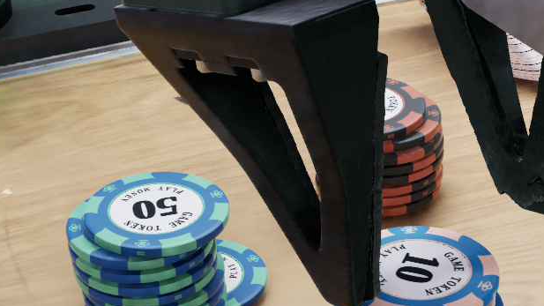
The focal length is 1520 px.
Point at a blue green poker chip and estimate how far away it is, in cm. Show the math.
Pixel: (147, 211)
Opposite edges: (82, 214), (230, 214)
Apparent size = 230 - 82 = 148 px
Physical size ≈ 4.0 cm
Distance from the camera = focal length · physical size / apparent size = 1520 · 4.0 / 148 = 41.1 cm
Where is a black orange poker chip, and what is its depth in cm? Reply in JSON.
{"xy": [429, 120], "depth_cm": 46.6}
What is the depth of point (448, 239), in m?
0.382
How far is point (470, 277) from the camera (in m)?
0.368
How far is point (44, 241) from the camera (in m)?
0.462
